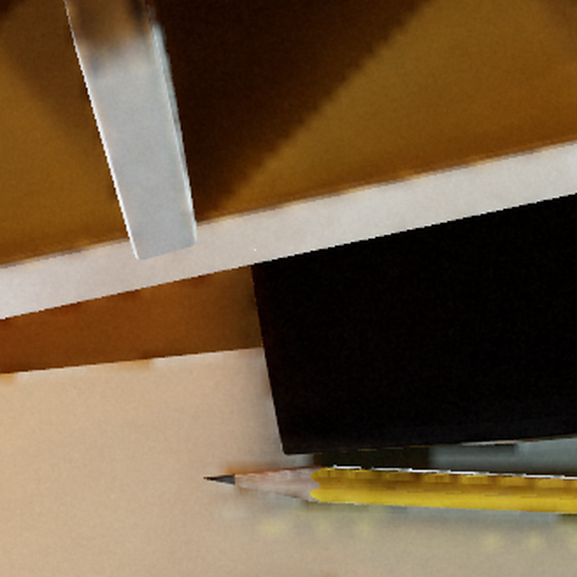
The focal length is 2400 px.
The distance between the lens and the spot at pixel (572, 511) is 18 inches.
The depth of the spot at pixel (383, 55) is 13 inches.
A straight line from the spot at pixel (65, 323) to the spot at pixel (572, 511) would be 4 inches long.
